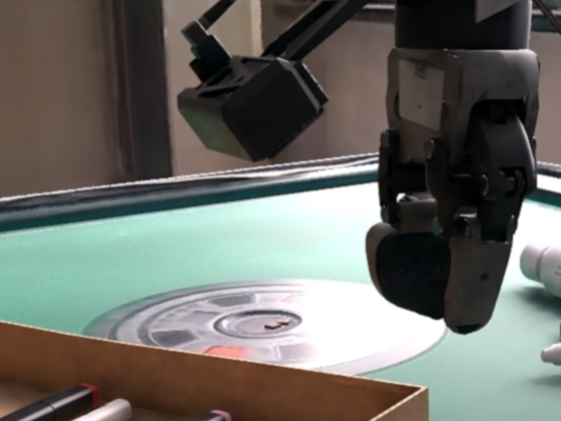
**Question:** Estimate the true distance between point (195, 413) and point (300, 115). Report lengths in cm. Roughly is fine. Spell it out.
**Answer:** twenty-five centimetres

**Question:** Estimate the true distance between point (303, 100) and point (4, 324). Report lengths in cm. Roughly is fine. Spell it out.
**Answer:** thirty-three centimetres

**Question:** Estimate the true distance between point (463, 330) and point (439, 68). Report lengths in cm. Roughly is fine. Spell it out.
**Answer:** eleven centimetres

**Question:** Which has the lower depth value, point (439, 68) or point (4, 324)?
**Answer:** point (439, 68)

